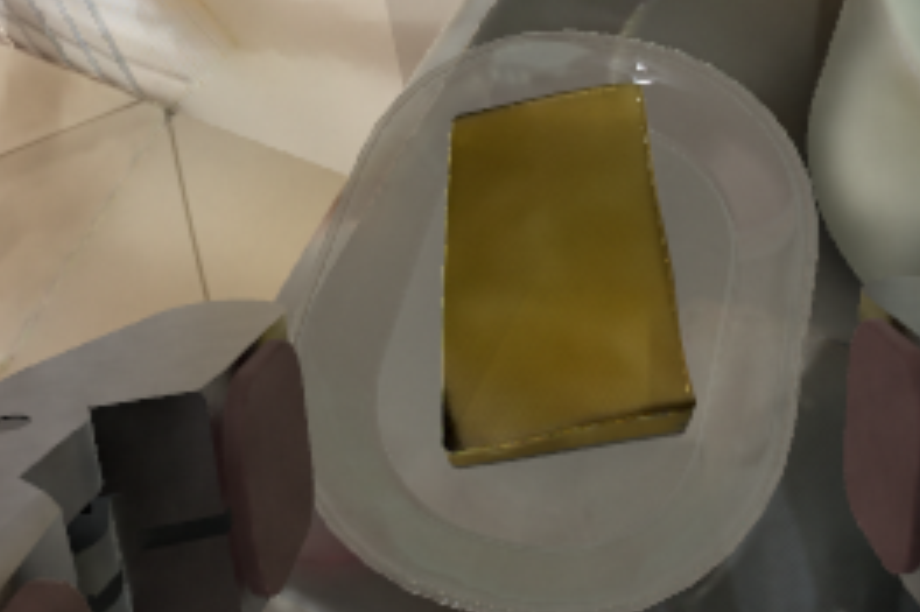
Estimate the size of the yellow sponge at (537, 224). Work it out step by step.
Physical span ≈ 12.0 cm
Edge pixels: (518, 102), (573, 451)
Span in the image = √((573 − 518)² + (451 − 102)²) = 353 px
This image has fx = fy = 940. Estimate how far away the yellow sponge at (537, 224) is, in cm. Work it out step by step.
Depth = focal length × physical span / span in the image = 940 × 12.0 / 353 = 32.0 cm
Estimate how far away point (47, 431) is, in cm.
7.8
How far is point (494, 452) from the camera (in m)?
0.281
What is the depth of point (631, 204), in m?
0.302
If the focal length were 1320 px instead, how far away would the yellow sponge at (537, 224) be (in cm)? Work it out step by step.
Depth = focal length × physical span / span in the image = 1320 × 12.0 / 353 = 44.9 cm
